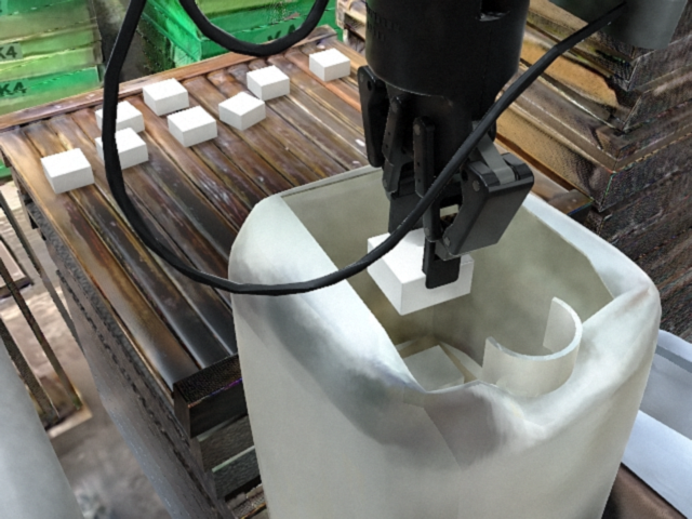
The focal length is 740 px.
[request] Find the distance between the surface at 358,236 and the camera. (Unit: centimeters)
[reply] Approximately 67.0 cm
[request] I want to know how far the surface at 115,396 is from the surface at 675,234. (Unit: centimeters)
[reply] Approximately 91.0 cm
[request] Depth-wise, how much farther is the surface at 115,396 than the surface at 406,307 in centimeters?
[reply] Approximately 77.1 cm
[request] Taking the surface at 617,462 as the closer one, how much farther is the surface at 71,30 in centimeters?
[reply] Approximately 125.7 cm
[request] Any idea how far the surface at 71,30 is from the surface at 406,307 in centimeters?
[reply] Approximately 165.3 cm
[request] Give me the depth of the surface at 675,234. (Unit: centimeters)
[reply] Approximately 112.4 cm
